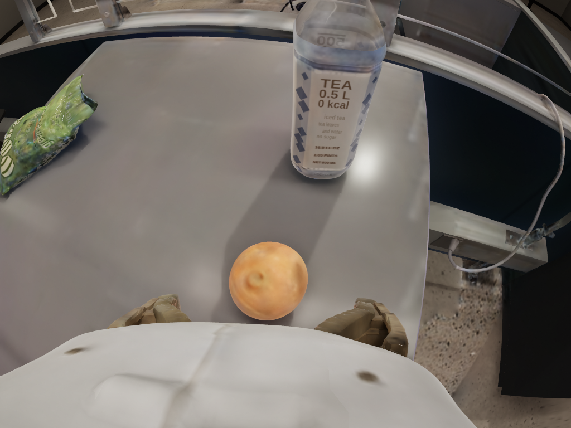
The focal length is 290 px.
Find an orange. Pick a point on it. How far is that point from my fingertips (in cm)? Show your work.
Where the fingertips would meet: pixel (267, 315), depth ≈ 17.0 cm
Orange: pixel (274, 291), depth ≈ 17.6 cm
Ahead = object depth - fingertip depth = 17.6 - 17.0 = 0.6 cm
Right of the fingertips ≈ 0.4 cm
Down from the fingertips ≈ -1.4 cm
Total distance = √(ahead² + right² + down²) = √(0.6² + 0.4² + (-1.4)²) = 1.6 cm
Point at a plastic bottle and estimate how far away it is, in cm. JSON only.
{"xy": [324, 113], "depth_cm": 19.4}
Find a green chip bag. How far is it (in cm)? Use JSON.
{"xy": [31, 144], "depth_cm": 26.5}
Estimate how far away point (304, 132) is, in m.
0.22
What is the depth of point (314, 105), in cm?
18.8
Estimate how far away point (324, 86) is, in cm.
17.2
